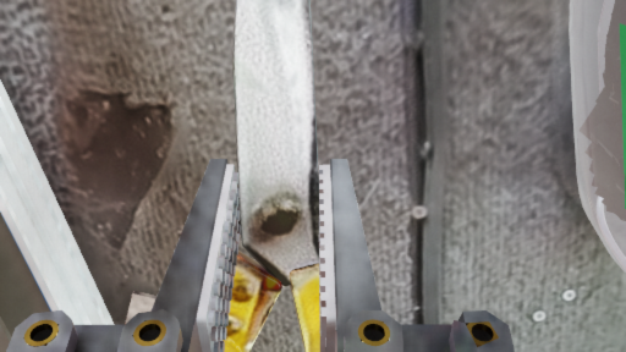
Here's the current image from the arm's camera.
depth check: pixel [275, 175] vs pixel [157, 308], which is farther
Reply in plain English. Answer: Pixel [275, 175] is further.
Does pixel [254, 251] or pixel [199, 216] sit farther from the camera? Reply in plain English. Answer: Pixel [254, 251] is further.
Looking from the camera, how much further away is pixel [16, 264] than pixel [192, 290], in centimeters? Reply in plain English. Answer: My estimate is 10.5 centimeters.
